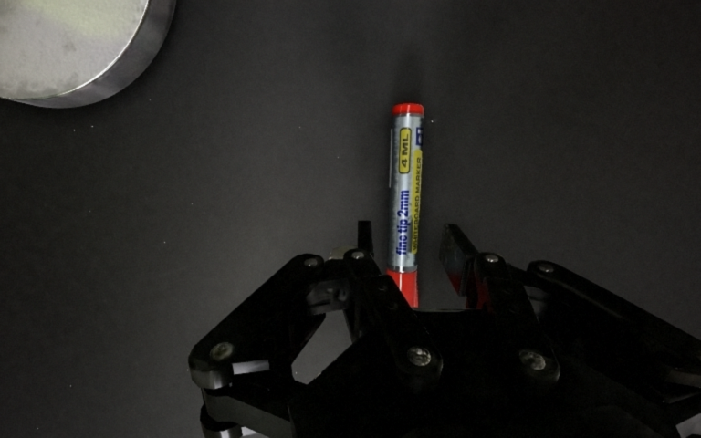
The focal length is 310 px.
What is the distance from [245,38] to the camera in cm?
18.0

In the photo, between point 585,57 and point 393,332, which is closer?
point 393,332

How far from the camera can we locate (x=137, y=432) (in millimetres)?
214

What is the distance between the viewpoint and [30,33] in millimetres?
162

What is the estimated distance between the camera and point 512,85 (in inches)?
7.14

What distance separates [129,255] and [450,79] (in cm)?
22.3

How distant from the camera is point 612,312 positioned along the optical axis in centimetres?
9.4

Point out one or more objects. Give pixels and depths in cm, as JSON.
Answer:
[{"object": "marker", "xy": [401, 257], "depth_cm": 17.7}]

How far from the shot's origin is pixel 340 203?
19.2cm

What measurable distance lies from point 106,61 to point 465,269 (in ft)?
0.68

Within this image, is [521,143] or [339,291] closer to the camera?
[339,291]

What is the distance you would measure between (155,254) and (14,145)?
105 millimetres

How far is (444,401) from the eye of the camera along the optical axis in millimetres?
69

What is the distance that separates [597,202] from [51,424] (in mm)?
384

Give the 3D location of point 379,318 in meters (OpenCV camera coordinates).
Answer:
(0.008, 0.027, 0.083)

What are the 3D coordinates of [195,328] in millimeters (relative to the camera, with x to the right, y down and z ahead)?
(-100, 71, 203)

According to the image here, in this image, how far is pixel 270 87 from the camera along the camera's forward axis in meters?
0.18
